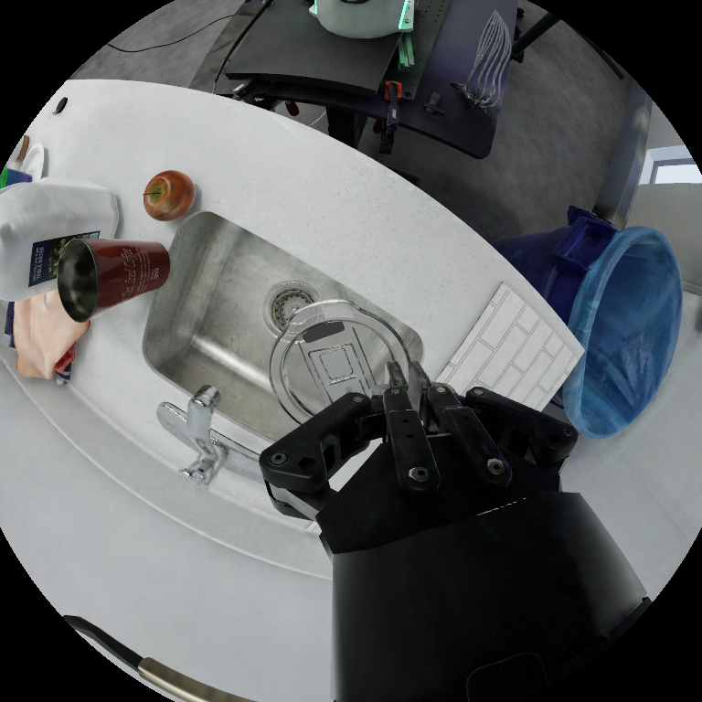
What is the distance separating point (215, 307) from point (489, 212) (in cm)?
121.6

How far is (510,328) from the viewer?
0.33m

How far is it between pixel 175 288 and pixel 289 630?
62.1cm

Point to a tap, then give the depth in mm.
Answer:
(199,413), 205 mm

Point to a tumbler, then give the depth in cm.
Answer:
[101, 262], 16.7 cm

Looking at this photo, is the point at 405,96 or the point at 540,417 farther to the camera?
the point at 405,96

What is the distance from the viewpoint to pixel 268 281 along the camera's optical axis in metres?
0.46

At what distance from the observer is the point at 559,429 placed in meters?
0.09

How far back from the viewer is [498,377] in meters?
0.35

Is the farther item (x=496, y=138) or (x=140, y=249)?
(x=496, y=138)

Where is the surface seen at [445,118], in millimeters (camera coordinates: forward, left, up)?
(330, -166, 408)

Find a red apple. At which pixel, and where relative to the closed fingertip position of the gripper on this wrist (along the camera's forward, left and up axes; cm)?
(166, 187), offset (4.4, 23.8, 19.8)

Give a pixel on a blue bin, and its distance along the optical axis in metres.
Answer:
[611, 322], 0.640 metres

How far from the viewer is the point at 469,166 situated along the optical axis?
965mm

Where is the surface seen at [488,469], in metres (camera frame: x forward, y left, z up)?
(0.069, -0.042, -0.036)

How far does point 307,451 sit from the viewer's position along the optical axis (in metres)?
0.09

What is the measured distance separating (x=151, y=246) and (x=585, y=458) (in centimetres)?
116.5

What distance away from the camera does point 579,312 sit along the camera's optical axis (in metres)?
0.38

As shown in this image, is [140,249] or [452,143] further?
[452,143]

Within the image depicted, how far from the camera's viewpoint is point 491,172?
38.10 inches

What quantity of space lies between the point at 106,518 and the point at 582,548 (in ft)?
1.85
